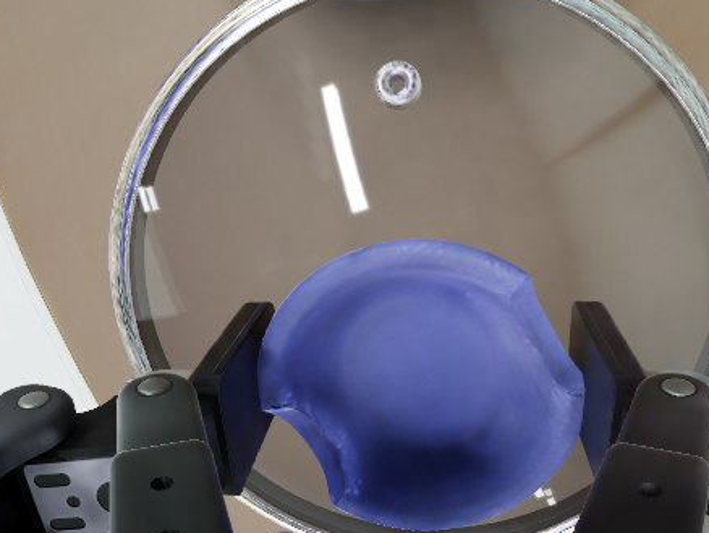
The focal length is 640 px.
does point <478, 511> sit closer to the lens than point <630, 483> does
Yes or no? No.
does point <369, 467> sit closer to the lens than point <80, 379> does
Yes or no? Yes.
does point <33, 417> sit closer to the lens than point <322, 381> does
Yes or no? Yes.
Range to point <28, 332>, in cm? 36.3 centimetres.
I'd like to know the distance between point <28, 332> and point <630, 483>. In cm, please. 38.3 centimetres.
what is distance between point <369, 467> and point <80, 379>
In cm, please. 29.5 centimetres.
